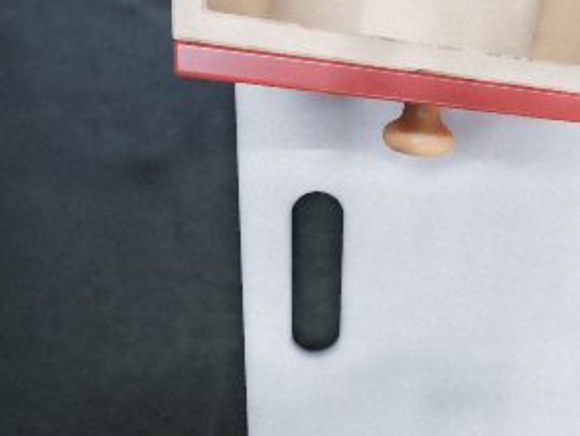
Which one's nearer, the surface at (263, 91) or the surface at (470, 413)?
surface at (263, 91)
Camera distance of the surface at (14, 375) (mm)?
247
is the camera less than 400 millimetres away from the surface at (75, 72)
(Y/N)
Y
How far does the surface at (217, 204) lie from the point of view of this shot (mm)?
209
